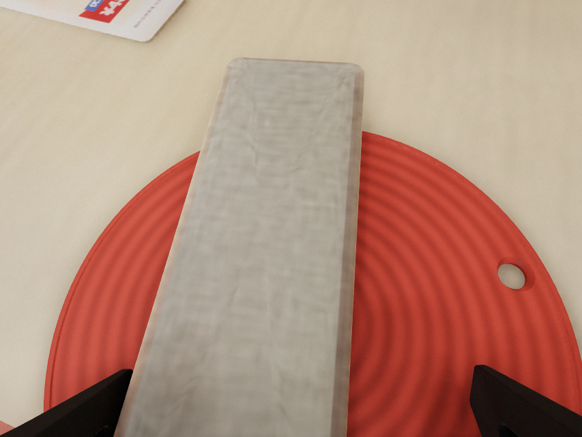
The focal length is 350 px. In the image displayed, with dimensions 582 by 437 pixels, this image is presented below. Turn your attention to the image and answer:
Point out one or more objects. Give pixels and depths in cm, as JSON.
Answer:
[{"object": "grey glasses case", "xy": [269, 295], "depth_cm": 10.0}]

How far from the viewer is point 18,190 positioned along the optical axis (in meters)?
0.157

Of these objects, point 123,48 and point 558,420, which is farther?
point 123,48

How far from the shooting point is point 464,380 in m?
0.111

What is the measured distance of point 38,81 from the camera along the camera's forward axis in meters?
0.189

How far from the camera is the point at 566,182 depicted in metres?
0.146

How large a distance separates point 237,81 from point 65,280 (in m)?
0.104

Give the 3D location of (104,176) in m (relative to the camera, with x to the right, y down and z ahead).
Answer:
(-0.085, -0.019, 0.158)

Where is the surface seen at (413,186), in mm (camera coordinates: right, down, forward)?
(50, -13, 144)

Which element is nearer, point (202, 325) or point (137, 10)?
point (202, 325)

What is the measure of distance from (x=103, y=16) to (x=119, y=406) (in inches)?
8.59

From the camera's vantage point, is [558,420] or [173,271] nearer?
[558,420]

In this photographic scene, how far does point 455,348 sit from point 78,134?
0.616 ft

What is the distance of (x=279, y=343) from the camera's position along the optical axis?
0.094 metres

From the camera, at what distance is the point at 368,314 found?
0.399 ft

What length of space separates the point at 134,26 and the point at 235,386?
20.8 cm

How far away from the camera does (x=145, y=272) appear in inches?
5.22

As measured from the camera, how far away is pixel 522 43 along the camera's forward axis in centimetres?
18.5
